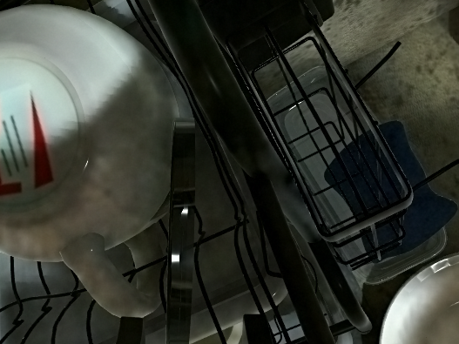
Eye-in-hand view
fingertip line-up move for the black dish rack at pixel column 220, row 82: 0 inches to the right; 3 inches up
tool-frame planar gripper move to the white mug at pixel column 70, row 182: 2 inches to the left; 2 inches up
the white mug at pixel column 70, row 182 distance from lens: 8 inches
